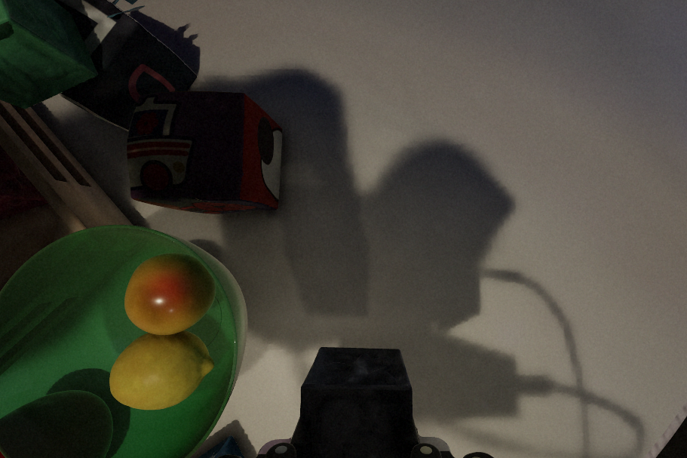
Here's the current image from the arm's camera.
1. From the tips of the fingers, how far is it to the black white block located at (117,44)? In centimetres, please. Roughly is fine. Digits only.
29
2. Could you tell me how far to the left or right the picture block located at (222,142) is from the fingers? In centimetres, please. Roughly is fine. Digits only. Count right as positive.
-9
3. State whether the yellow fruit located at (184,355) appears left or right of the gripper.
left
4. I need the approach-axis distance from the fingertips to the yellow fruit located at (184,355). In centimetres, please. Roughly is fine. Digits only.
5
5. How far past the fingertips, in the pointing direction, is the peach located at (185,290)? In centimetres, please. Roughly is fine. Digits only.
4
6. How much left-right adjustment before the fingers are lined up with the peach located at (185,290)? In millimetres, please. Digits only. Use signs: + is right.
-122
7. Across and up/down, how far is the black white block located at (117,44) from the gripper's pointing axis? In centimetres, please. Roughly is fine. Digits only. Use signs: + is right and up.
-17, 23
